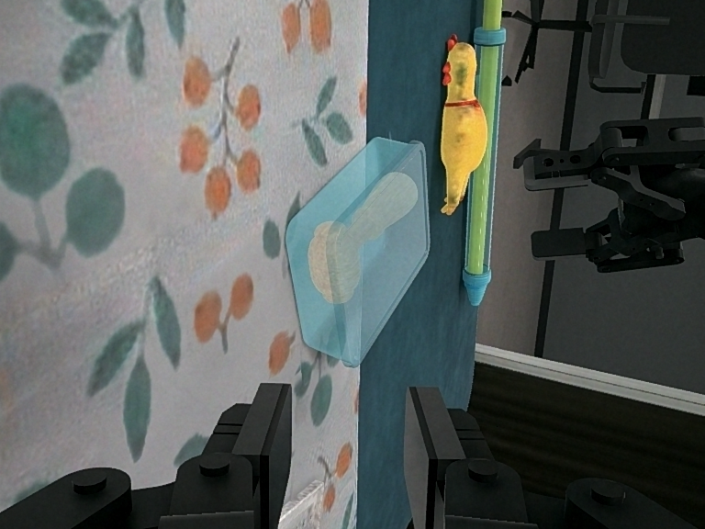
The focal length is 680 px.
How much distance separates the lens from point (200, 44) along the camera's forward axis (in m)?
0.298

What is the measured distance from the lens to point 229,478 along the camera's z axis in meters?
0.108

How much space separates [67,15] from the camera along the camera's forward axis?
23.3 centimetres

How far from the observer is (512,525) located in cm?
8.8

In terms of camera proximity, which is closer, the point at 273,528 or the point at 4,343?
the point at 273,528

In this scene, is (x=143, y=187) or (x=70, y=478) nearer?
(x=70, y=478)

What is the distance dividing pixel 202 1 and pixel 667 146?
0.263 metres

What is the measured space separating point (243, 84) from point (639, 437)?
799 millimetres

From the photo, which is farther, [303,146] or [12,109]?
[303,146]

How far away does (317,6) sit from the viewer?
38.3 cm

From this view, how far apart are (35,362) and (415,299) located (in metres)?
0.432

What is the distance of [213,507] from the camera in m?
0.100

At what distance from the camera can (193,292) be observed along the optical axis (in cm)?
32.4

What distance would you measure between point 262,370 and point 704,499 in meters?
0.771

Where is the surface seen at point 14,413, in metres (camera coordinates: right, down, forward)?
(-0.120, 0.053, 0.241)

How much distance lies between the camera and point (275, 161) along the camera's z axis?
0.371 m

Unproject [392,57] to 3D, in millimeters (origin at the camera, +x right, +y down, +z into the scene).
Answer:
(29, -151, 496)
